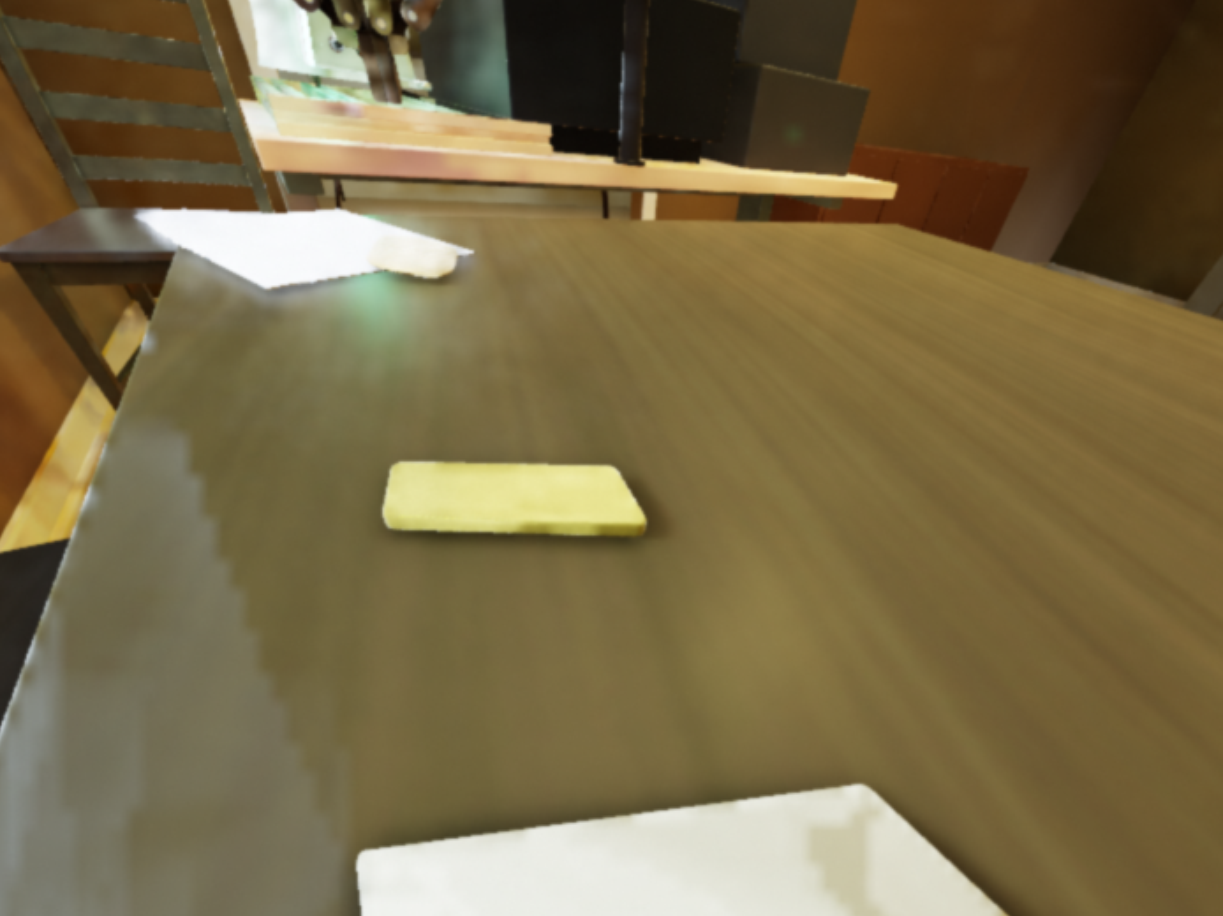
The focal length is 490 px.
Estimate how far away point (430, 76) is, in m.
0.937
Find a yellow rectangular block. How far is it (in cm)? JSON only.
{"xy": [582, 499], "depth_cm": 18.0}
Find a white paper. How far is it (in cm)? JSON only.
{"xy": [244, 245], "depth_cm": 36.3}
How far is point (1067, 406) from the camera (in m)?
0.324
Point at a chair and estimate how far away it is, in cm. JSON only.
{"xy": [96, 258], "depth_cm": 106.4}
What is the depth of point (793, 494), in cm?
21.1
